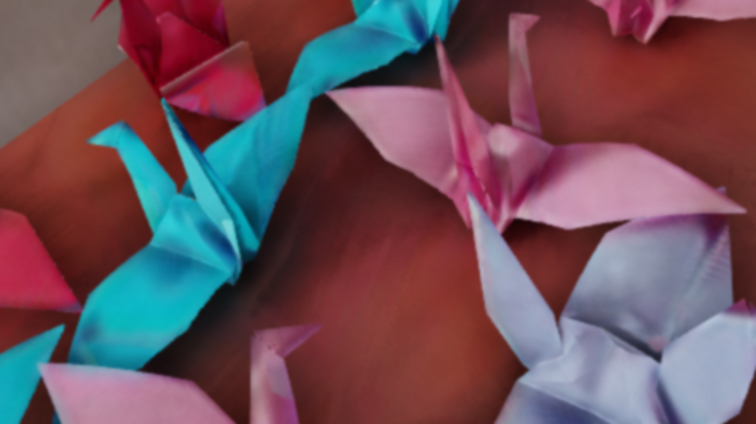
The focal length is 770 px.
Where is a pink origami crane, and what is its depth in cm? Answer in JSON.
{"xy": [448, 163], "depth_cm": 22.3}
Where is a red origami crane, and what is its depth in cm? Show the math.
Location: (165, 40)
Opposite edges: (133, 62), (222, 4)
Span in pixels = sqrt((222 - 133)^2 + (62 - 4)^2) = 106 px
True span ≈ 4.0 cm
Depth = focal length * true span / span in pixels = 770 * 4.0 / 106 = 29.1 cm
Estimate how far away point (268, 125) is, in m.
0.239
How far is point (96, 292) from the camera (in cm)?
20.9
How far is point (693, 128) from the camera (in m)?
0.239
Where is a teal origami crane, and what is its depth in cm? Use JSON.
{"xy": [260, 152], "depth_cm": 23.0}
